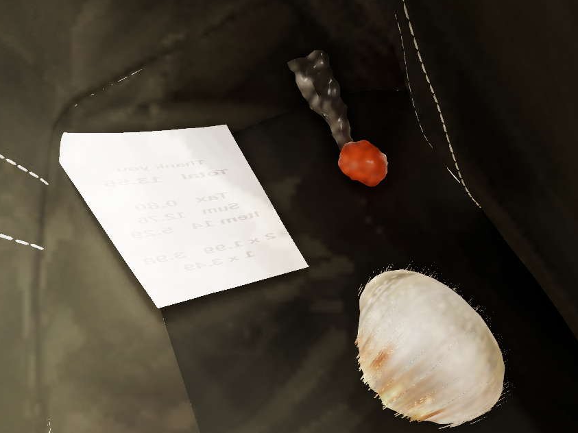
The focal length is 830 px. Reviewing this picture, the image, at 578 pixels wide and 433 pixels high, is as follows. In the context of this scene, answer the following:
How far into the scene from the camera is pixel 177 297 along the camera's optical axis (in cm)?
28.3

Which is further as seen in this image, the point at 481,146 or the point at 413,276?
the point at 413,276

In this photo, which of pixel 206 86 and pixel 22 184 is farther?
pixel 206 86

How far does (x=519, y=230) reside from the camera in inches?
8.24

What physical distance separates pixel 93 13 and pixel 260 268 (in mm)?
104

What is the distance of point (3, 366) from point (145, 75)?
119mm

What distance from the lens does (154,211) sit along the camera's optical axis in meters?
0.297

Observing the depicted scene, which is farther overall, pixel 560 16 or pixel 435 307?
pixel 435 307

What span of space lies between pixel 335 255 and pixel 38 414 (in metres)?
0.118

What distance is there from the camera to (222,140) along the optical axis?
32.0cm

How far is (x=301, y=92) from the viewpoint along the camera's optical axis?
32.7cm

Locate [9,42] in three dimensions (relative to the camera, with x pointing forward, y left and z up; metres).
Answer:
(0.253, 0.086, 0.054)

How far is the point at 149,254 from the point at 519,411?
14.1 cm

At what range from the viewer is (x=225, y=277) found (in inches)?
11.43

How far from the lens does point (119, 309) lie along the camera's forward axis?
0.948ft

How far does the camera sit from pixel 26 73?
0.883 ft

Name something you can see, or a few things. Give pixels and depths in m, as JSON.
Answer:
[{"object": "till slip", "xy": [204, 234], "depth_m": 0.297}]

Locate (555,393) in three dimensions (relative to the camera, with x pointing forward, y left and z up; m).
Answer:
(0.304, -0.097, -0.065)
